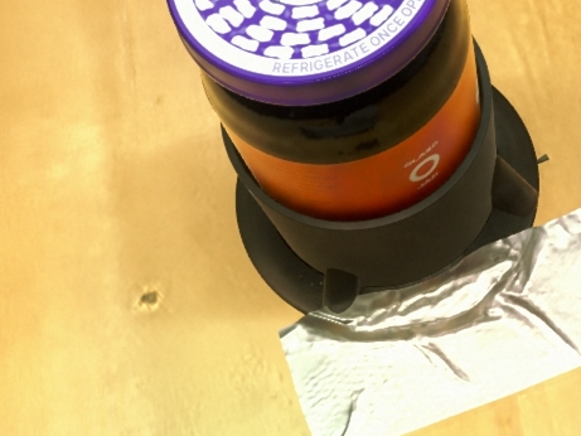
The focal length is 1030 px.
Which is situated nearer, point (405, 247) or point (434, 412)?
point (405, 247)

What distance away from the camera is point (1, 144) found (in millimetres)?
396

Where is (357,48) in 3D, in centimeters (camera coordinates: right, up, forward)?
(1.4, 3.6, 22.1)

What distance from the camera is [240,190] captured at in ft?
1.203

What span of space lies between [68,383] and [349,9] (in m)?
0.187

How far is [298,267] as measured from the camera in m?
0.345

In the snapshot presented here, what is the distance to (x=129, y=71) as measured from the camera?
396 millimetres

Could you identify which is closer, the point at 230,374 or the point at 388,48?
the point at 388,48

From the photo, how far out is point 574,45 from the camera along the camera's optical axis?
0.362 m

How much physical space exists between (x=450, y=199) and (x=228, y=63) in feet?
0.290

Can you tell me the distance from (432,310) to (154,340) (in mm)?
96

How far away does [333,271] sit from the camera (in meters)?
0.326

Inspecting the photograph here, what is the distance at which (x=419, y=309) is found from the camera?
333 mm

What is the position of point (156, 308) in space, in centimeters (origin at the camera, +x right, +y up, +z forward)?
(-4.6, -3.1, 36.0)

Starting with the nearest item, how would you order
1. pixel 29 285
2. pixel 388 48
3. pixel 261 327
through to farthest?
1. pixel 388 48
2. pixel 261 327
3. pixel 29 285

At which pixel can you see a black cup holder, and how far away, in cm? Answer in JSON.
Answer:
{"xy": [383, 321], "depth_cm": 33.5}

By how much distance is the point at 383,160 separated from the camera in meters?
0.256

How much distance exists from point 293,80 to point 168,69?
0.179 metres
